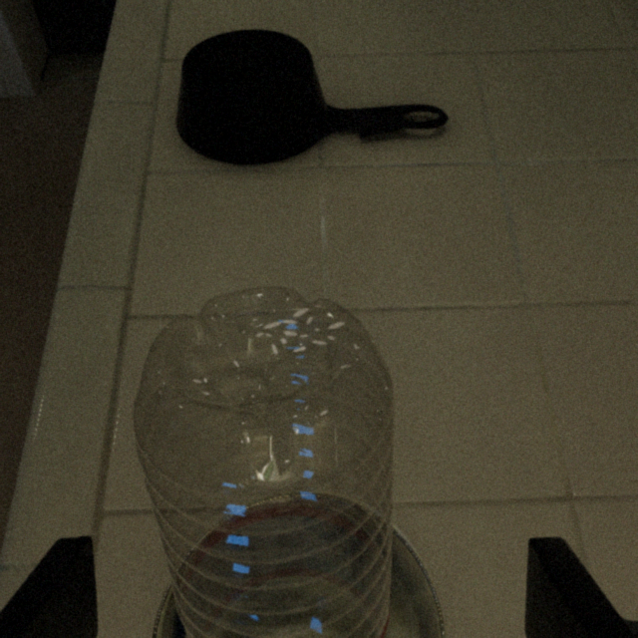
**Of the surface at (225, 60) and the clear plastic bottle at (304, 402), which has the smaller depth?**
clear plastic bottle at (304, 402)

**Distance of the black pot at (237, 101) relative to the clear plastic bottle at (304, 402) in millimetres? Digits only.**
327

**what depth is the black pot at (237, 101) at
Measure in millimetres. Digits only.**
446

